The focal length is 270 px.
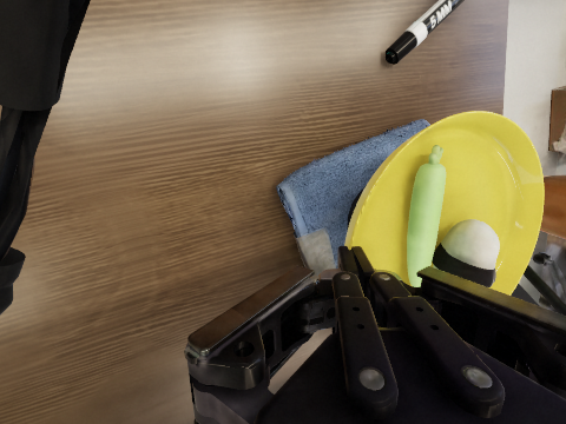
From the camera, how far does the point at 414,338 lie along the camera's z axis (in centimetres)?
8.2

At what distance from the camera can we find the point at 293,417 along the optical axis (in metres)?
0.063

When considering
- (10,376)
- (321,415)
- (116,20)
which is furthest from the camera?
(10,376)

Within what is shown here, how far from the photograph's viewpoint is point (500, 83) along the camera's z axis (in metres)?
0.296

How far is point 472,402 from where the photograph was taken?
60 mm

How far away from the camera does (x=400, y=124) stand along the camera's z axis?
275 millimetres

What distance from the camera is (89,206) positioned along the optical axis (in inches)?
8.76

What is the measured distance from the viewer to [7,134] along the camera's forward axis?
0.070m

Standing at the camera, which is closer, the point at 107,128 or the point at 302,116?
the point at 107,128

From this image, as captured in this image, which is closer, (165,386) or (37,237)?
(37,237)

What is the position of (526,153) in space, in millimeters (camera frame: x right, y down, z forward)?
(181, -43, 190)

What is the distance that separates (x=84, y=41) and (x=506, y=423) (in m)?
0.286

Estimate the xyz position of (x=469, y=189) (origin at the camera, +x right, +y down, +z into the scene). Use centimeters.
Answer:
(14.2, -1.7, 19.6)

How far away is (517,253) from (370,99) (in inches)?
7.53

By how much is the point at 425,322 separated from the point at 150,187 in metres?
0.219

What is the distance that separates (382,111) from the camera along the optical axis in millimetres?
267

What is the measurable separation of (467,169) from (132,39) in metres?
0.261

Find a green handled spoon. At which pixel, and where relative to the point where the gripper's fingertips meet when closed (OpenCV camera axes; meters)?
(422, 216), offset (0.049, -0.027, 0.003)
